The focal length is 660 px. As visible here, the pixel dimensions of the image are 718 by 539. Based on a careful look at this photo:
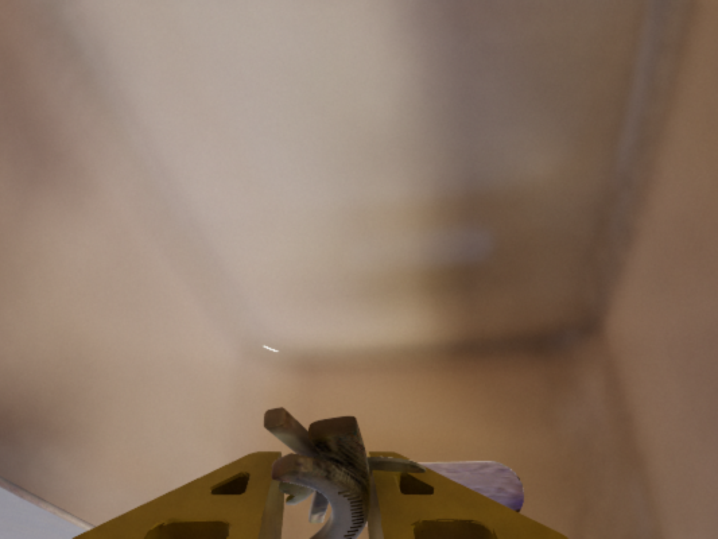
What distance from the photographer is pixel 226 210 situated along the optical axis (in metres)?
0.248

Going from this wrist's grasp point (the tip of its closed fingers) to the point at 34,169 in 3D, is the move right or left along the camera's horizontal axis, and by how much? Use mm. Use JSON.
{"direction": "left", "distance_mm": 82}

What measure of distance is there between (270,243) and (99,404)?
0.297ft

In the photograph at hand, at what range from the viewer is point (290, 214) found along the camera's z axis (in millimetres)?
249

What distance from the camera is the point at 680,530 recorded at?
0.762ft

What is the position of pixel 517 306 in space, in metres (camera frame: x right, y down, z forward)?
(0.071, 0.017, 0.298)

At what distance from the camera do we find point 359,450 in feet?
0.308

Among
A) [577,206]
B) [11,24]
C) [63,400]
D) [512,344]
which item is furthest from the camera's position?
[512,344]

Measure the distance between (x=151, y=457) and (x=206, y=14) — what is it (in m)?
0.154

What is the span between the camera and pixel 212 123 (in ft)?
0.697

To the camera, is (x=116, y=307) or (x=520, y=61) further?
(x=116, y=307)

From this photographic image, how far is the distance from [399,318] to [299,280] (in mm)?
54

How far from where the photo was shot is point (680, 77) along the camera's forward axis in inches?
7.19

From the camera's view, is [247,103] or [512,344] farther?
[512,344]

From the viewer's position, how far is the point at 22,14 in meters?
0.171

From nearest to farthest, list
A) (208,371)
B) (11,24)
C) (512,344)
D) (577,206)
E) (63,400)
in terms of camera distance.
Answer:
(11,24) < (63,400) < (577,206) < (208,371) < (512,344)

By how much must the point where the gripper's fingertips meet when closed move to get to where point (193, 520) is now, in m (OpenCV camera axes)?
(-0.017, -0.001, -0.025)

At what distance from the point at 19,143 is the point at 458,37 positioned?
122 mm

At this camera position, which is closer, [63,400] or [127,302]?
[63,400]

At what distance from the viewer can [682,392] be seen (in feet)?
0.712

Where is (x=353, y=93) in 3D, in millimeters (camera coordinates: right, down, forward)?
(-2, -54, 202)

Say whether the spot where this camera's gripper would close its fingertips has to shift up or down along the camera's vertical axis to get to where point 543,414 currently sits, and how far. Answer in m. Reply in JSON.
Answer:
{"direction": "down", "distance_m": 0.031}

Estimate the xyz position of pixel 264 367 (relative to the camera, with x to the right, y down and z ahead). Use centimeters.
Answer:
(-4.7, 4.9, 32.7)

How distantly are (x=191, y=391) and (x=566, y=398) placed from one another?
167 mm

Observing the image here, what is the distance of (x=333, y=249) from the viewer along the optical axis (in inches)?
10.50

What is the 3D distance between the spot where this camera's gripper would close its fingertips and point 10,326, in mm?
101

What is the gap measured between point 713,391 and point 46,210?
197mm
